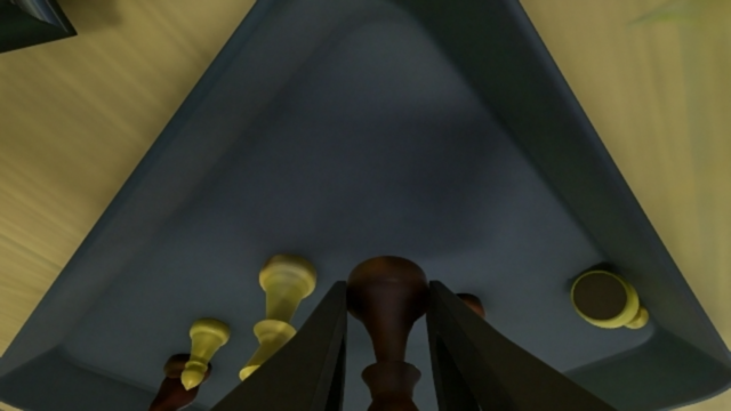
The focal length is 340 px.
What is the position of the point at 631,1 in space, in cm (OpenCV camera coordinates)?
(7.6, -5.9, 9.8)

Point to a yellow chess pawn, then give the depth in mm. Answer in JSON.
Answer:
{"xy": [214, 338], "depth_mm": 187}

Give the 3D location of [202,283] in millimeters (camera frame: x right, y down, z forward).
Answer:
(-83, 40, 173)

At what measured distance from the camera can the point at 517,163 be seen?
128 mm

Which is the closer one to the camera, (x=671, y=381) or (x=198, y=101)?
(x=198, y=101)

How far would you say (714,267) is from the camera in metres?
0.165

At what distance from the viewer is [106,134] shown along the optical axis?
12.5 centimetres

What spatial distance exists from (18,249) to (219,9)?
16.0 cm

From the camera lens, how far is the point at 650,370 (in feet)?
0.659

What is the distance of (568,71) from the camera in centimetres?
11.0

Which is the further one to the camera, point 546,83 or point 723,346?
point 723,346

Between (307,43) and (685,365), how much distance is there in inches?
10.04

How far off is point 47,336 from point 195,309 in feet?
0.250

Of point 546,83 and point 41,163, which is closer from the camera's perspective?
point 546,83

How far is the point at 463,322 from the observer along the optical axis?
0.232ft

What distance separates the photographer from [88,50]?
10.8 centimetres

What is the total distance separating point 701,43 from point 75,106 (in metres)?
0.206

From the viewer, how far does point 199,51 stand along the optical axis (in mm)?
107
